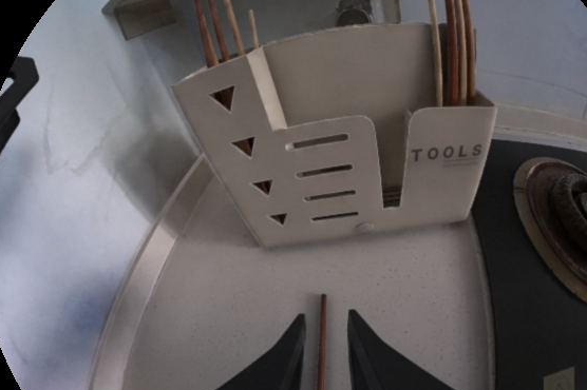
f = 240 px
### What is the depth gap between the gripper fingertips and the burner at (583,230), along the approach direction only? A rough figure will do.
The gripper's remaining advance to be level with the burner at (583,230) is 4 cm.

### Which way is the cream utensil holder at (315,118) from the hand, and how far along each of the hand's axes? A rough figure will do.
Using the gripper's own axes, the move from the fingertips to the cream utensil holder at (315,118) is 1 cm to the left, 10 cm up and 11 cm forward.

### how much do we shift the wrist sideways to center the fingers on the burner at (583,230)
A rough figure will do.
The left-right offset of the burner at (583,230) with respect to the end effector is 26 cm to the right.

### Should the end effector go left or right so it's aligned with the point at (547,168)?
In this image, the point at (547,168) sits on the gripper's right.

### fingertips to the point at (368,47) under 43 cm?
yes

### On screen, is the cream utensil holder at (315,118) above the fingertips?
Yes.

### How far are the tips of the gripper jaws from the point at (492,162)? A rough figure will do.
Distance from the fingertips to the point at (492,162): 28 cm.

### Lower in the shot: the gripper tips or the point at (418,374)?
In the shot, the point at (418,374) appears lower than the gripper tips.

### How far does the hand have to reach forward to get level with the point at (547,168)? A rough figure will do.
The point at (547,168) lies ahead of the gripper tips, along the gripper axis, by 14 cm.

